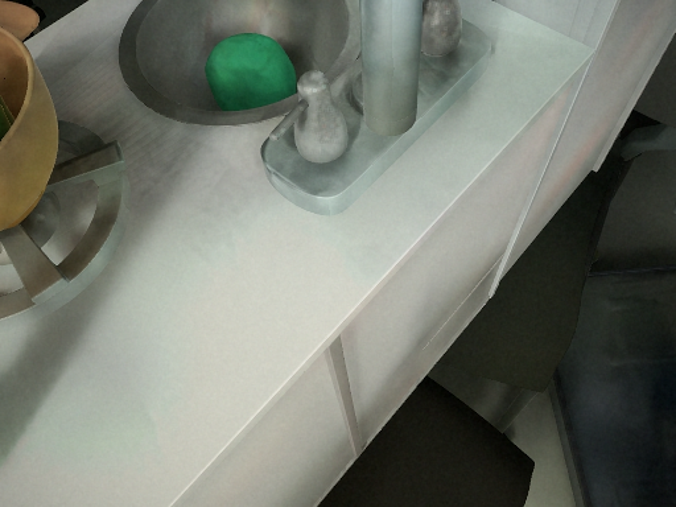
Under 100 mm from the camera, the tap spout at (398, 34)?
No

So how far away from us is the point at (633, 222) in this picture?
1255 mm

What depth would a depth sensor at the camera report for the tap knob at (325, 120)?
264 mm

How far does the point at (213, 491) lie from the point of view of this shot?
280 mm

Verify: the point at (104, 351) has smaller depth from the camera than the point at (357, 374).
Yes

